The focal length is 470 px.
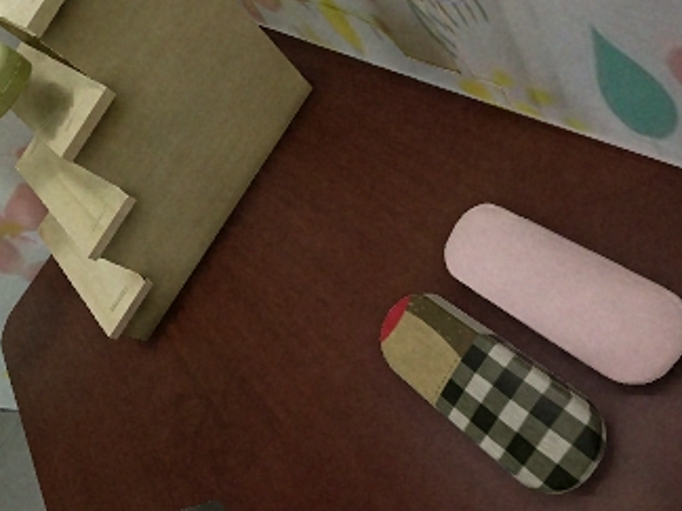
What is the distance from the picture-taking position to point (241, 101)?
1.644 ft

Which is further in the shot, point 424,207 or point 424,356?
point 424,207

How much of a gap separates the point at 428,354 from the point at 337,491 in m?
0.129

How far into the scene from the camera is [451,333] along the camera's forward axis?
0.298 metres

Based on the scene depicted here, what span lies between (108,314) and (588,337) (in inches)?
17.81

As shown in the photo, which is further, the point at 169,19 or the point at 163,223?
the point at 163,223

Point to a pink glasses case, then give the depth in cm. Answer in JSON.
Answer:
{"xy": [563, 293], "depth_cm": 26.9}

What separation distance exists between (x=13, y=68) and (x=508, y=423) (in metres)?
0.445

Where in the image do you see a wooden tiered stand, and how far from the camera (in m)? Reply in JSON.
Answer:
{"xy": [146, 144], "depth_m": 0.457}

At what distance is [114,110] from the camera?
0.430m

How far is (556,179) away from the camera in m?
0.342

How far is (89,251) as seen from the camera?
0.444 metres

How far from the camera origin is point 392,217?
0.412 metres

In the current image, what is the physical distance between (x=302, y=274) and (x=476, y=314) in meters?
0.176

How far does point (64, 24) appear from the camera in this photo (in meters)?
0.387

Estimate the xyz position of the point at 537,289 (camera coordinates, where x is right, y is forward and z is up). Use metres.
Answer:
(0.120, 0.280, -0.021)

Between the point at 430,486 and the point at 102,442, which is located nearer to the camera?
the point at 430,486

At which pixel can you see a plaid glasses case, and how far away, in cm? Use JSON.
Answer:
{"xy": [554, 444], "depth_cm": 24.1}

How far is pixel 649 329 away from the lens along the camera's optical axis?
239 mm

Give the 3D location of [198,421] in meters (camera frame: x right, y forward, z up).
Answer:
(-0.134, 0.443, -0.159)
